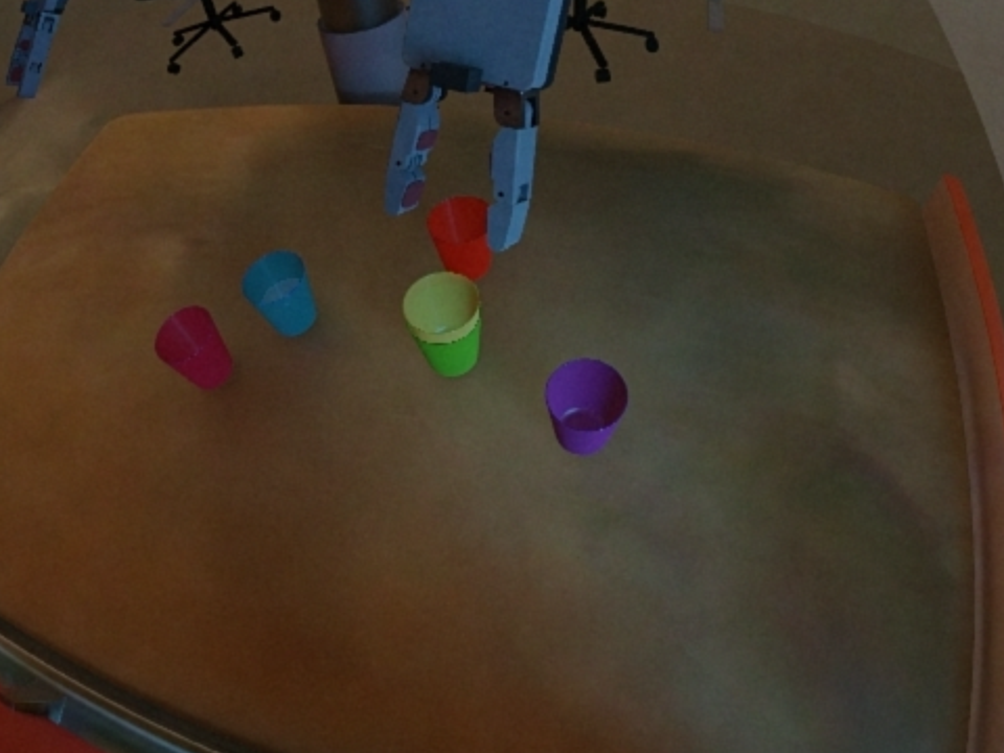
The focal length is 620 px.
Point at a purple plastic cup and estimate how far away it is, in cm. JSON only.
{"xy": [584, 425], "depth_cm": 65.3}
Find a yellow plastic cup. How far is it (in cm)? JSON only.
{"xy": [436, 308], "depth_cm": 65.9}
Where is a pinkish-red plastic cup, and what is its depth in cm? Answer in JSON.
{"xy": [195, 327], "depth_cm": 66.3}
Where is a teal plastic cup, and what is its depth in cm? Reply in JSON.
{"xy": [287, 312], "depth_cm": 65.9}
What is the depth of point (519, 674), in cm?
54.2
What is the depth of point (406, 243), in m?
0.774
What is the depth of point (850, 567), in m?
0.576
